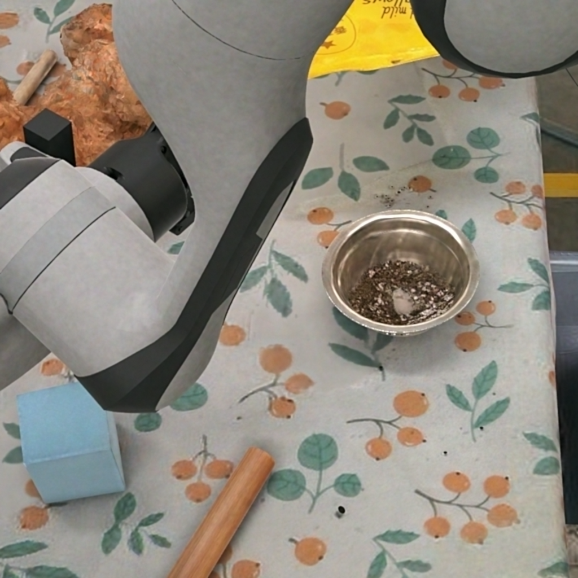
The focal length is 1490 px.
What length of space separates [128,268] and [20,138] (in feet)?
1.167

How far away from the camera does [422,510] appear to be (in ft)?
3.877

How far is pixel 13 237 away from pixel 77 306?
0.187 ft

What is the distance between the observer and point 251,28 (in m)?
0.735

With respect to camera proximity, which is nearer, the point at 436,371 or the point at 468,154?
the point at 436,371

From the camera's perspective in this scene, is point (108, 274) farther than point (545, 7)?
Yes

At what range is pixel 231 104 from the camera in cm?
77.4

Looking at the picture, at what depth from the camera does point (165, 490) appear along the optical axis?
1212mm

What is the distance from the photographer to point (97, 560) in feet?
3.861

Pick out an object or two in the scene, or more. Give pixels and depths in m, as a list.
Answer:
- wooden stick [23,97]: 1.491 m
- wooden rod [206,548]: 1.147 m
- blue cube [49,433]: 1.172 m
- steel bowl [380,232]: 1.318 m

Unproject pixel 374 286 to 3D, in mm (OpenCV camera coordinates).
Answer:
(76, -2, 1320)

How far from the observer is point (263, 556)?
1.169 meters

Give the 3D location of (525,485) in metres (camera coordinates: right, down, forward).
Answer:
(0.189, 0.157, 1.189)

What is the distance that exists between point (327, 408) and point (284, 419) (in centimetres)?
3.7

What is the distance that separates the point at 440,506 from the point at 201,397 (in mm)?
226

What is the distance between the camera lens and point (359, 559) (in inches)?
45.68

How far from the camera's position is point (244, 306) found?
1.322 m

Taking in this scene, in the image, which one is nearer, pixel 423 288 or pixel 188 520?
pixel 188 520
